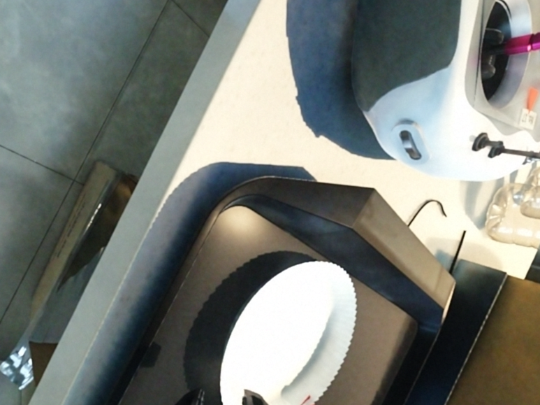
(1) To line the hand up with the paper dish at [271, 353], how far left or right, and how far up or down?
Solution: Right 0.029 metres and up 0.003 metres.
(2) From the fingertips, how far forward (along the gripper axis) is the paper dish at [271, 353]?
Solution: 0.058 metres.
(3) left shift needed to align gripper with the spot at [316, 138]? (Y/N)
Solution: N.
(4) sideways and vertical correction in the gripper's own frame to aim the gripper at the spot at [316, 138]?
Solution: Right 0.052 metres and up 0.128 metres.
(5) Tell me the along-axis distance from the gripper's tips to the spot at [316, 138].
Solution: 0.027 metres.
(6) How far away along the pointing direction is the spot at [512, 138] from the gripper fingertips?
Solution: 0.018 metres.
